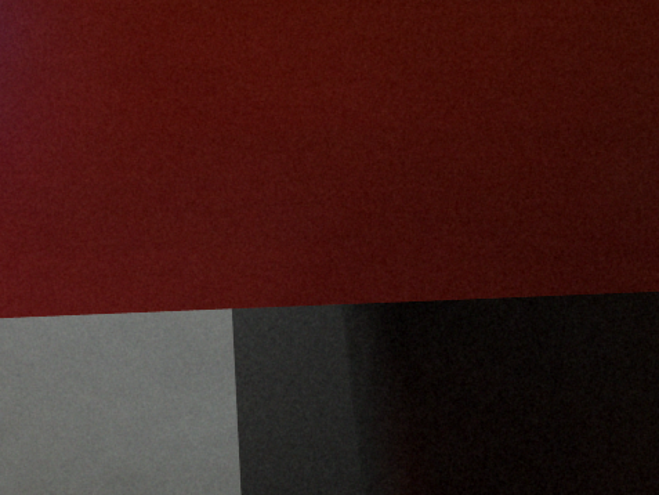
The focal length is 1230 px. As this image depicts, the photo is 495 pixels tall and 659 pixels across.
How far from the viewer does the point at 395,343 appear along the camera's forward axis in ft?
1.35

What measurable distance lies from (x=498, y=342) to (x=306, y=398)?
7.7cm

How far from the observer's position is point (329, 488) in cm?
41.9

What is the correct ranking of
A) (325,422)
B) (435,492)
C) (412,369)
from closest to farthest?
(435,492) → (412,369) → (325,422)

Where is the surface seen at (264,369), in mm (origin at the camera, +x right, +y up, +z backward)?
(-27, -51, -513)

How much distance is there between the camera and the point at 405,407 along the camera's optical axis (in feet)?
1.30

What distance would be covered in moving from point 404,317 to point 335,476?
58mm

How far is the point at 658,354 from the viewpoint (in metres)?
0.45

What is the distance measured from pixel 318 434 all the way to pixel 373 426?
0.04 m

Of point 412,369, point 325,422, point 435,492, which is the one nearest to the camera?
point 435,492

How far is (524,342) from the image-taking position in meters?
0.43

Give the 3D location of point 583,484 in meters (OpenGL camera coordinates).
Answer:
(0.081, -0.075, -0.400)

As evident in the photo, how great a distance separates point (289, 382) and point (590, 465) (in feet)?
0.41

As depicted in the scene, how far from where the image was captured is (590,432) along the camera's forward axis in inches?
16.31

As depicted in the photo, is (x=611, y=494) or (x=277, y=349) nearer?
(x=611, y=494)

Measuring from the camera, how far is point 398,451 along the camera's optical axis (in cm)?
38.8

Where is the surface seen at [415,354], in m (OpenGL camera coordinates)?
(0.028, -0.035, -0.409)

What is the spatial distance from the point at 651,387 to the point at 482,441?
0.07 meters

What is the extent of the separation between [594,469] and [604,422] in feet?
0.07

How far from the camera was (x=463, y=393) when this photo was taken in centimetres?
40.6

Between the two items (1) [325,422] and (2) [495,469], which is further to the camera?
(1) [325,422]

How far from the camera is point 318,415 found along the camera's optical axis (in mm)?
440

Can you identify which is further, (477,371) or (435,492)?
(477,371)
